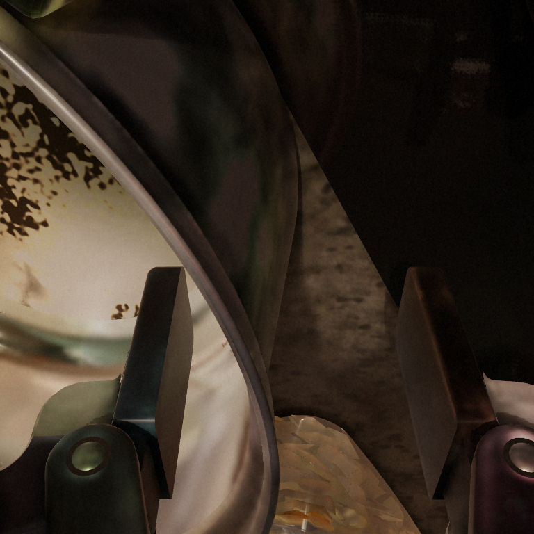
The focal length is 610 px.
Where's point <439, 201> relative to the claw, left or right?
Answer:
Right
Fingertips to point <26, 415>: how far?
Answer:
About 123 mm
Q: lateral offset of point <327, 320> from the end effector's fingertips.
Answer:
14 mm right
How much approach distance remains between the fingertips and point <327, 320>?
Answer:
About 48 mm
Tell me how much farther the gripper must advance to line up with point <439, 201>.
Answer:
About 41 mm
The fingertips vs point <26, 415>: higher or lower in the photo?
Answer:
Higher
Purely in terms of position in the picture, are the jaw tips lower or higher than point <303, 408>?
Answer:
Higher
